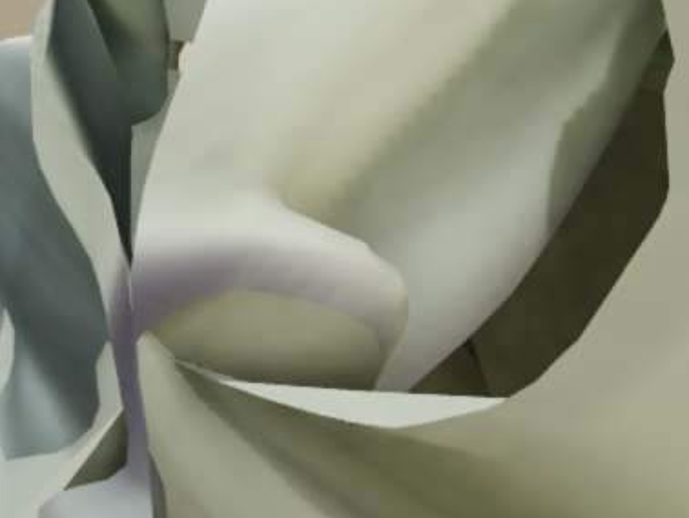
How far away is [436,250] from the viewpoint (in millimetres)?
161

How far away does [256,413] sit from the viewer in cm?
12.7

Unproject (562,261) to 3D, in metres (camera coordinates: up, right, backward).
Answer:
(-0.001, 0.046, -0.338)

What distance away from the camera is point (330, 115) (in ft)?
0.447

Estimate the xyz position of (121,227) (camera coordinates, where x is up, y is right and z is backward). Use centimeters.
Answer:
(0.3, -2.2, -15.7)

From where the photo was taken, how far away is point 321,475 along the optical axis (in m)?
0.131

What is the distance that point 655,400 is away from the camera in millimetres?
121

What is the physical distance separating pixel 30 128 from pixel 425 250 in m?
0.043

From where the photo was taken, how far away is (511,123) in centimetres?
16.8

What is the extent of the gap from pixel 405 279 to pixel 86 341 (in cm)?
3.6

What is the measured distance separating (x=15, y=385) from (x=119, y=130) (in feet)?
0.096

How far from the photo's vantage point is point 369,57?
0.135 m

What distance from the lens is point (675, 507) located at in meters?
0.125

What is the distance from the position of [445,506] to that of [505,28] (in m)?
0.048

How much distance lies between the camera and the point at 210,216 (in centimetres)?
12.6

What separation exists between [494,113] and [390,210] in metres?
0.016

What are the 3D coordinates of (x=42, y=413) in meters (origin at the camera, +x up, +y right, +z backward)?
(-0.015, -0.030, -0.163)
